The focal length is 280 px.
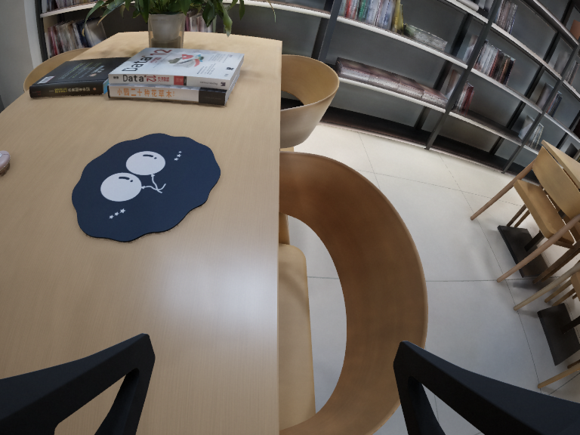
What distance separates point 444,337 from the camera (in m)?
1.076

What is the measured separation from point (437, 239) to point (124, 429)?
1700 millimetres

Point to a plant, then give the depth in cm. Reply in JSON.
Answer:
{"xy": [157, 10], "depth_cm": 51.7}

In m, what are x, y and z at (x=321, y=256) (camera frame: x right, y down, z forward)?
(0.142, 0.176, 1.260)

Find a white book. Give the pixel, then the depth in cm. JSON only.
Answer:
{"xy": [149, 93], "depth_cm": 47.5}

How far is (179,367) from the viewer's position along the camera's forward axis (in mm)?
209

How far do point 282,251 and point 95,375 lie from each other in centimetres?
63.1

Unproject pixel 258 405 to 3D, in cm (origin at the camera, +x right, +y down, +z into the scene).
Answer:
(-2.7, 16.0, 20.2)

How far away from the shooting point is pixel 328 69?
836 millimetres

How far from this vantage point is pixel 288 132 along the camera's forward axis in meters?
0.695

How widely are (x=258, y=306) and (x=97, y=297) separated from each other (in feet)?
0.544

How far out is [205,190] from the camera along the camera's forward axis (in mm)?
348

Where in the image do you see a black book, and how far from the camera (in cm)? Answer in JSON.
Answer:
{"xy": [78, 71], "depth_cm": 49.0}

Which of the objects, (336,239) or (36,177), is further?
(336,239)

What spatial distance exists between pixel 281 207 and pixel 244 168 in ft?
0.647

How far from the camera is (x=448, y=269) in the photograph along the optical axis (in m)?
1.354

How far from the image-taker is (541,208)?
1.218m

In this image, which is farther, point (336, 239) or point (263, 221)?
point (336, 239)

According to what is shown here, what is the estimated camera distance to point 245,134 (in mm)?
456

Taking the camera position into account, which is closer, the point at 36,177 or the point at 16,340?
the point at 16,340
